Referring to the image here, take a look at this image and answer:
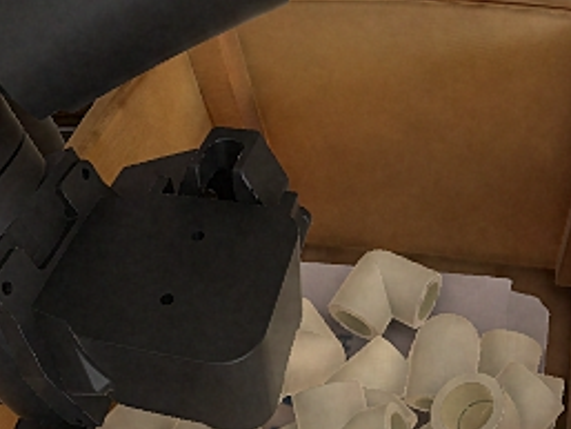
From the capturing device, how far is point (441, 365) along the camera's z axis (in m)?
0.251

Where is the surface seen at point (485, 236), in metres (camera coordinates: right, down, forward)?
(0.164, 0.017, 0.459)

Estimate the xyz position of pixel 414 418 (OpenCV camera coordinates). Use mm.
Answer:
(62, 101, 268)

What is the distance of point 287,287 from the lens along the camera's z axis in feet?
0.439

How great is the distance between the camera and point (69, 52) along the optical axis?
108 millimetres

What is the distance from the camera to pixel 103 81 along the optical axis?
120 millimetres

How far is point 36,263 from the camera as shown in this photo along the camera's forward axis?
5.35 inches

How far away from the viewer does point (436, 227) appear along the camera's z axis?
0.470 meters

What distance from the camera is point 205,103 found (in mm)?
388

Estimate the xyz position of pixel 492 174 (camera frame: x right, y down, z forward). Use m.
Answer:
(0.147, -0.031, 0.400)

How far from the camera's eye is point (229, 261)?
0.134m

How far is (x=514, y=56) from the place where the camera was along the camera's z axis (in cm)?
31.4

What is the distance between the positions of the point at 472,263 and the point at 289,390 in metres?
0.259
